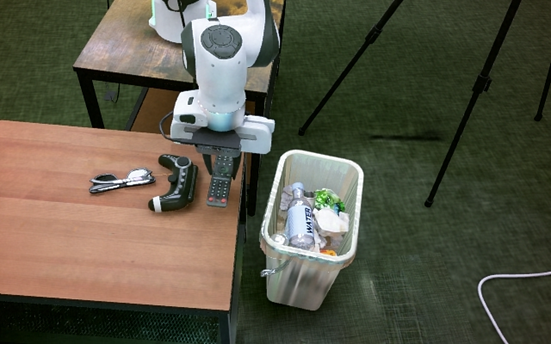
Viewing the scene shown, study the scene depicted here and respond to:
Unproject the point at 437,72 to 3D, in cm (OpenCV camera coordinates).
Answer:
(76.4, -46.8, 224.6)

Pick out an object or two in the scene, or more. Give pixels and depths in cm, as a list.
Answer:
- tripod [479, 88]: 140.7 cm
- black game controller [186, 195]: 105.4 cm
- bottle [298, 236]: 119.3 cm
- crumpled white paper [340, 226]: 122.8 cm
- black sunglasses [139, 178]: 108.2 cm

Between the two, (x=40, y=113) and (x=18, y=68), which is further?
(x=18, y=68)

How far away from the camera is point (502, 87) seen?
7.263 ft

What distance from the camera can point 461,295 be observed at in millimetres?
1496

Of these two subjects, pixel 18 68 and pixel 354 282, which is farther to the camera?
pixel 18 68

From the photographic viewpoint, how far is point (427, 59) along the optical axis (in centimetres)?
230.7

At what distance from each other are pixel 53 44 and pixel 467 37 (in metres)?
2.022

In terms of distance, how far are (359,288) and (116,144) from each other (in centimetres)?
83.9

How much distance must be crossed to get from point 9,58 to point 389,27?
1.802 m

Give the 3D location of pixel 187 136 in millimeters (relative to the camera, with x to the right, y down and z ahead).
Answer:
(-174, -71, 942)

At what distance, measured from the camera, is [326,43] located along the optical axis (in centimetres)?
232.5

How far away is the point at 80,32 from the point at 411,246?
174.8cm

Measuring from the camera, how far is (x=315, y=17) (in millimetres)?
2467

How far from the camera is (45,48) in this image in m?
2.118

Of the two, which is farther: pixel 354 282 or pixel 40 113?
pixel 40 113

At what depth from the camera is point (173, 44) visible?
1.299 m

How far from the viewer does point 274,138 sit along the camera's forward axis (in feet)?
6.154
